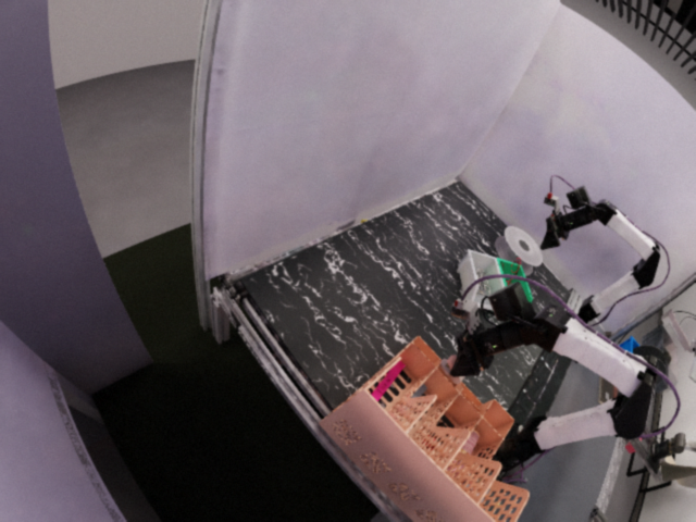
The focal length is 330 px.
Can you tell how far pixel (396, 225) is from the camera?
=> 42.3in.
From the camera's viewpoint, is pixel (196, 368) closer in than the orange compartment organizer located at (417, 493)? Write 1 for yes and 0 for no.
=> 0
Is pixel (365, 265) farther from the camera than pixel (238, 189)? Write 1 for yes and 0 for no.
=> 1
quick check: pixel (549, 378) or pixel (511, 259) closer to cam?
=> Pixel (549, 378).
